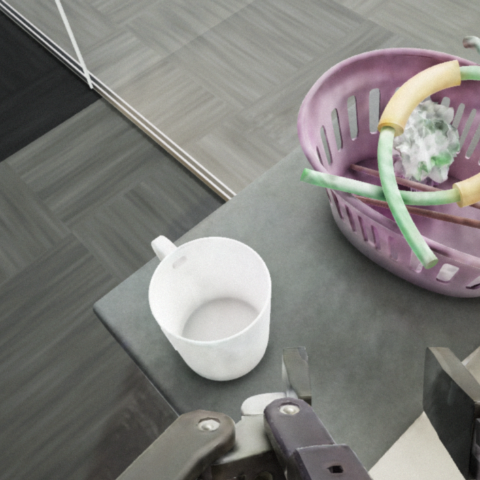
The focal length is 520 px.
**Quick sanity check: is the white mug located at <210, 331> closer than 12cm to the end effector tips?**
nope

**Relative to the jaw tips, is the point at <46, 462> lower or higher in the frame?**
The point at <46, 462> is lower in the frame.

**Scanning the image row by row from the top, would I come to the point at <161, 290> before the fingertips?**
Yep.

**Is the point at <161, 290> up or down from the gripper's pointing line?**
Move down.

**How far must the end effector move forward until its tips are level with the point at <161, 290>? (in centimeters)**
The point at <161, 290> is 16.5cm ahead.

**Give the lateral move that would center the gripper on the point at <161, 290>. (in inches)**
About 3.8in to the left, I think.

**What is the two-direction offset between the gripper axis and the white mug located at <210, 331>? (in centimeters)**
Go 6.8cm to the left and 6.7cm down.

